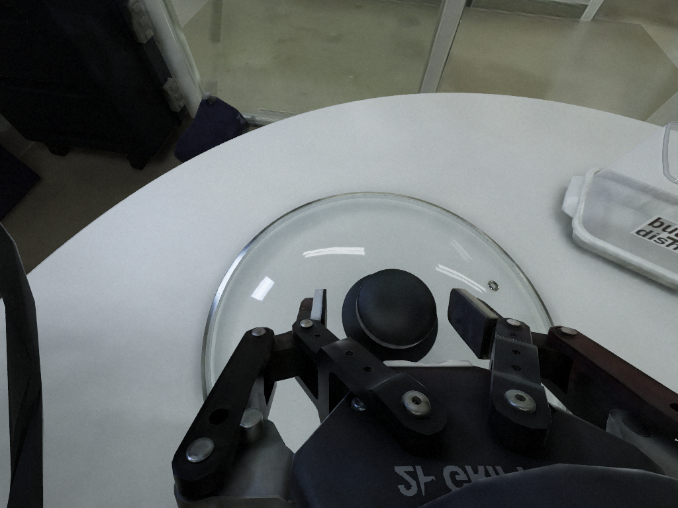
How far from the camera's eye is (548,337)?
113 mm

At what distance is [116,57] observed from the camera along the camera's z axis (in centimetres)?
96.1

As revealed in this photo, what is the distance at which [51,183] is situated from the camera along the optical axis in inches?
47.23

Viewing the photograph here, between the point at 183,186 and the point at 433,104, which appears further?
the point at 433,104

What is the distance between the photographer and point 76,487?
0.156 m

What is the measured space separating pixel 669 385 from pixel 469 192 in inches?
7.86

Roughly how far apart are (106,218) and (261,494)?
27.9 centimetres

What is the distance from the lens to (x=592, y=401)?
0.309 ft

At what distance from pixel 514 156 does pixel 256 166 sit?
0.277 m

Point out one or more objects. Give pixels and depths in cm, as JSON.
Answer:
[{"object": "plastic container", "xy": [577, 184], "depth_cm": 25.8}]

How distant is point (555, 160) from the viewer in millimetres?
302

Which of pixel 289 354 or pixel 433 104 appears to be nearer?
pixel 289 354

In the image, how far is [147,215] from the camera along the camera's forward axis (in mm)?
249

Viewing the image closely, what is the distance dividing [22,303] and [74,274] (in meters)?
0.202

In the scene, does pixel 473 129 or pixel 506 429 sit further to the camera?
pixel 473 129

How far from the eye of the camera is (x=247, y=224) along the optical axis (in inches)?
9.76

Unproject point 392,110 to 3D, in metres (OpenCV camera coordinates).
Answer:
(0.066, -0.174, 0.337)

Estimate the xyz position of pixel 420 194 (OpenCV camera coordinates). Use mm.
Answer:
(80, -58, 271)
